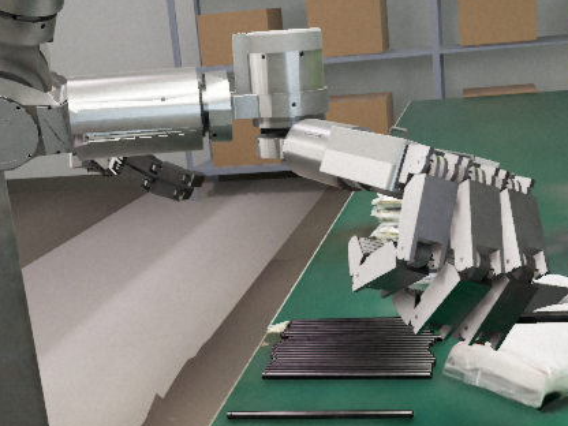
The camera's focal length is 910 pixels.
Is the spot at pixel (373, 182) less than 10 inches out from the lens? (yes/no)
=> No
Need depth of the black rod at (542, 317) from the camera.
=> Estimated at 23.6 inches.
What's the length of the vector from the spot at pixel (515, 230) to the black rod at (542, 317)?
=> Just about 3.2 inches.
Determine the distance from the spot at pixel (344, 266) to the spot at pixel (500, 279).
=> Just about 30.4 inches.
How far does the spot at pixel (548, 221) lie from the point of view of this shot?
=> The depth is 57.7 inches.
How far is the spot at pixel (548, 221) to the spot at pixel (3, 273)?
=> ~33.7 inches
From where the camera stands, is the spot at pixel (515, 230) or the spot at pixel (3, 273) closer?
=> I'd say the spot at pixel (515, 230).
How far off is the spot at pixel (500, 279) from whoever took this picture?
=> About 21.7 inches from the camera.
